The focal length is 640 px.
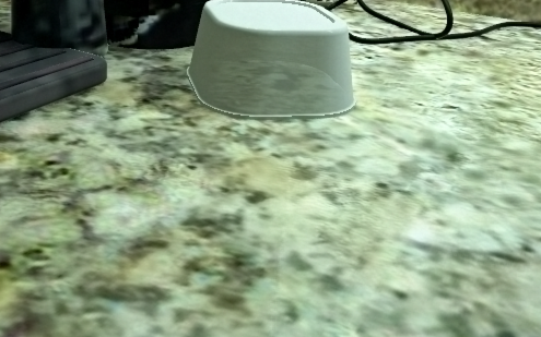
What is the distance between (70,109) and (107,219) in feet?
0.321

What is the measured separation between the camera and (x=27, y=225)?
200 millimetres

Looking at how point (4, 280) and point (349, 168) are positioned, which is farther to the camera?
point (349, 168)

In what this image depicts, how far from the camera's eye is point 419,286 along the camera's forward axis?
7.49 inches

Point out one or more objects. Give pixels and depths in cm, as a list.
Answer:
- white cup (253,62): 28.6 cm

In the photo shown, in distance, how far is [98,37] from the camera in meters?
0.345

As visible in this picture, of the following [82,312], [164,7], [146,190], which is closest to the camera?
[82,312]

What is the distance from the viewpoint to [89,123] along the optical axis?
273 mm

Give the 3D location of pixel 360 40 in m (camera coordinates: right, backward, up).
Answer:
(0.060, -0.425, 0.086)

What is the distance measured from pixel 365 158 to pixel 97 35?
171 millimetres

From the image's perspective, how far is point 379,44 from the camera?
42.9cm

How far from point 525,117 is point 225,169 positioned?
6.53 inches

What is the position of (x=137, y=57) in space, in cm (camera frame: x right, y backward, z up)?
(-7.8, -36.4, 6.5)

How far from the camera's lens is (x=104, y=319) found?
165 mm

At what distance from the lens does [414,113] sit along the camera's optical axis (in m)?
0.315

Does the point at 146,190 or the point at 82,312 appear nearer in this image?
the point at 82,312

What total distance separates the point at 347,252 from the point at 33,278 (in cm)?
9.2

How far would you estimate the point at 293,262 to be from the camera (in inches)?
7.68
